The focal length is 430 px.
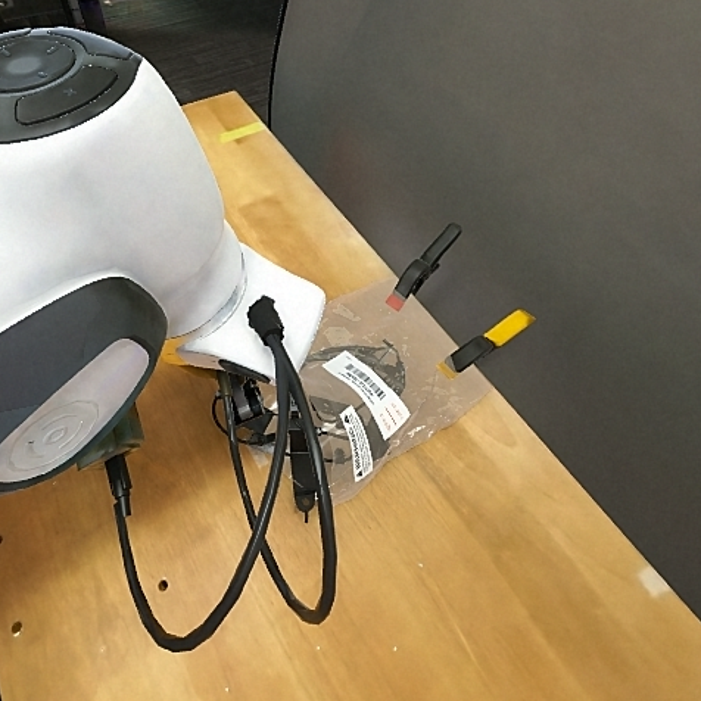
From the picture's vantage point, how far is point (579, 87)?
620 mm

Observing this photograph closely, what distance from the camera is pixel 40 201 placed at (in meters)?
0.108

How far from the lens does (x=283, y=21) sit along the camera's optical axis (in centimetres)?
103.8

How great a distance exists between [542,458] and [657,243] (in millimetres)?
337

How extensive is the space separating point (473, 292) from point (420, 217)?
0.667 ft

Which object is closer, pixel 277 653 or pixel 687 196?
pixel 277 653

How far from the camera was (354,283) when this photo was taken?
2.071ft

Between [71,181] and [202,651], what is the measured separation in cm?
45.4

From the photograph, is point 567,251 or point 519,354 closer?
point 567,251

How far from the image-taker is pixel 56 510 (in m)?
0.424

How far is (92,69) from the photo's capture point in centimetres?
10.8

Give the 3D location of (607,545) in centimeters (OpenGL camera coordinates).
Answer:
(26.8, -20.3, -56.4)

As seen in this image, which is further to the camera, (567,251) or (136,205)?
(567,251)

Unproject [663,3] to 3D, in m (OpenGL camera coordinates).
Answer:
(0.349, 0.405, -0.516)

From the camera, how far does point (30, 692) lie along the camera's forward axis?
37.1 cm

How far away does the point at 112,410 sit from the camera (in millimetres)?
169

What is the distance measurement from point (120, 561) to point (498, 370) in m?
0.815
